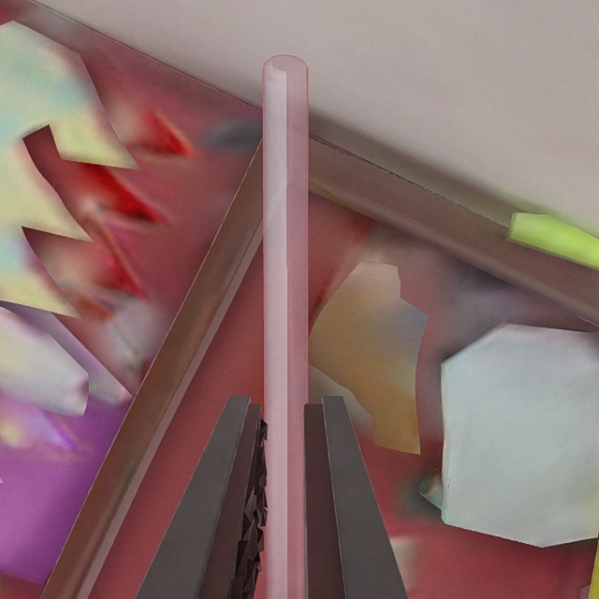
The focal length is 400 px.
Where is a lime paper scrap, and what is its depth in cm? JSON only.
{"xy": [524, 224], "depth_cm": 12.0}
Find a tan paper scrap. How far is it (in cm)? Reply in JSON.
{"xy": [370, 339], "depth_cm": 14.5}
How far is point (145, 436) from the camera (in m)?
0.127
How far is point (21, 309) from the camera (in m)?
0.147
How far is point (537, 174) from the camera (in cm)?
10.1
